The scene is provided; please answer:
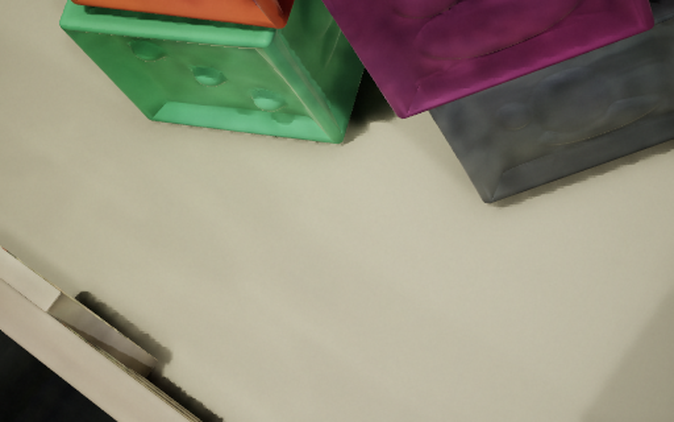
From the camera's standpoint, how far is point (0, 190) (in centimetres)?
40.6

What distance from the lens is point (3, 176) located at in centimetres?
40.8

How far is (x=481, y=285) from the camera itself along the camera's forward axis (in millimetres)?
353

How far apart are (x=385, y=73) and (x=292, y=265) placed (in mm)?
85

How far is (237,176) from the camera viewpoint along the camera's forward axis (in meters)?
0.385

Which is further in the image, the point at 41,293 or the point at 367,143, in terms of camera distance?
the point at 367,143

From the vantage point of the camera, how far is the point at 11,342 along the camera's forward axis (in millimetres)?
1278

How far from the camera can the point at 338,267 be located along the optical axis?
14.41 inches

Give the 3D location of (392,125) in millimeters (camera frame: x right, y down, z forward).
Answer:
(13, -20, 376)

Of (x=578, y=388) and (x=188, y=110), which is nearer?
(x=578, y=388)

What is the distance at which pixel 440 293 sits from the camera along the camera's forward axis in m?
0.355

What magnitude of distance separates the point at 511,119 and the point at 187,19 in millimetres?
74

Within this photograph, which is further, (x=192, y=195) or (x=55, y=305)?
(x=192, y=195)

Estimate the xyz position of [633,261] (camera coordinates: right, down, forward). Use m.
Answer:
(0.065, 0.011, 0.343)

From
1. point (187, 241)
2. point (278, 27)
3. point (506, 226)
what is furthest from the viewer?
point (187, 241)

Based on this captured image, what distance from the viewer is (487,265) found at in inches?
13.94

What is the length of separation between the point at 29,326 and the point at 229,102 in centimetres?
8.3

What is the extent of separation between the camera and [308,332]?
36.2 cm

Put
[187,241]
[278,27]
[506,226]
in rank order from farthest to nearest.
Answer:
[187,241] > [506,226] > [278,27]

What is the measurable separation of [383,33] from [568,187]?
8.4 centimetres

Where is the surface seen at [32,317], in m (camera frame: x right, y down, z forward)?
(-0.064, 0.022, 0.329)

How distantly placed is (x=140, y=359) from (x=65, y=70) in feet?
0.297

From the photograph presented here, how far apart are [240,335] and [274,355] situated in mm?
10
